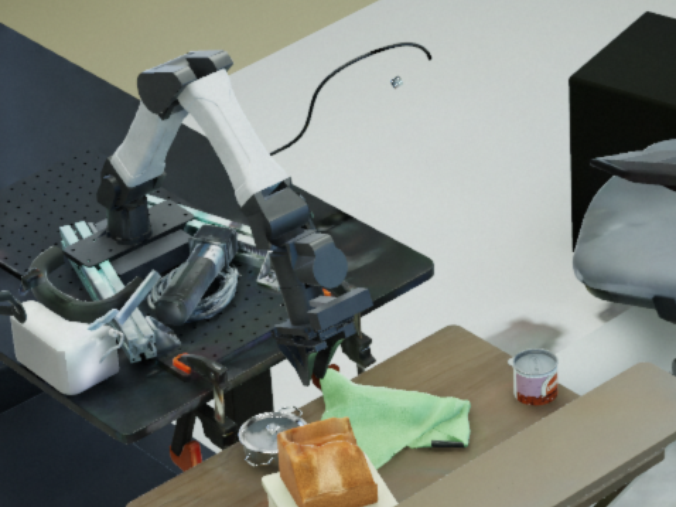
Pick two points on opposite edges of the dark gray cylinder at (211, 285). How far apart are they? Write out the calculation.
Real size: about 8.9 cm
Opposite edges: (181, 263), (230, 300)
Size in the image = sqrt((230 - 181)^2 + (300 - 263)^2) = 61 px
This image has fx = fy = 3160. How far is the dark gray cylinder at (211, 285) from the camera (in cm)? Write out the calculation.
Distance = focal length * real size / size in the image = 3160 * 8.9 / 61 = 461.0 cm
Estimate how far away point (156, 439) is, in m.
5.428
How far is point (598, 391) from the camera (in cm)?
433.2
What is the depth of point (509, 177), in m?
6.386
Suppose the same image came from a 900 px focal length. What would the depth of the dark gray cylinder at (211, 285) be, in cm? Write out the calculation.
Distance = focal length * real size / size in the image = 900 * 8.9 / 61 = 131.3 cm
